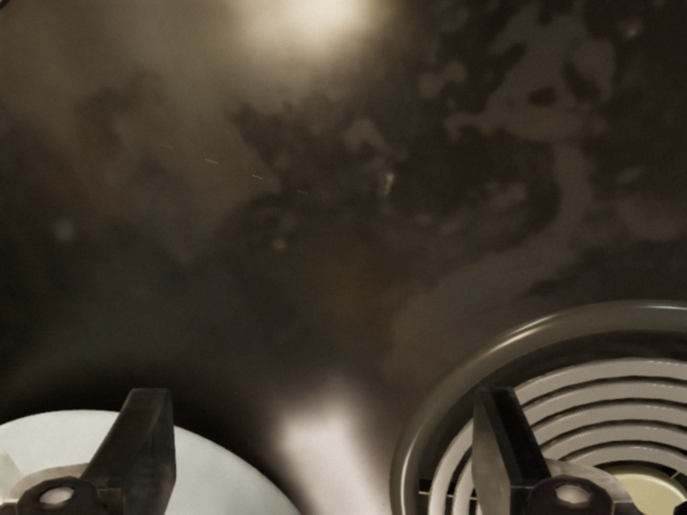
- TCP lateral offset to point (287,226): left by 2.0 cm
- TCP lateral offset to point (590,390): right by 11.1 cm
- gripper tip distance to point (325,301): 18.9 cm
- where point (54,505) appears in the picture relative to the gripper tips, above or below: below
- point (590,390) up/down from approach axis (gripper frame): down by 6.9 cm
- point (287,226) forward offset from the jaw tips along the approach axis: 18.0 cm
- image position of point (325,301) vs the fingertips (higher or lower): higher
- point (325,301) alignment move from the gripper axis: left by 0.4 cm / down by 3.6 cm
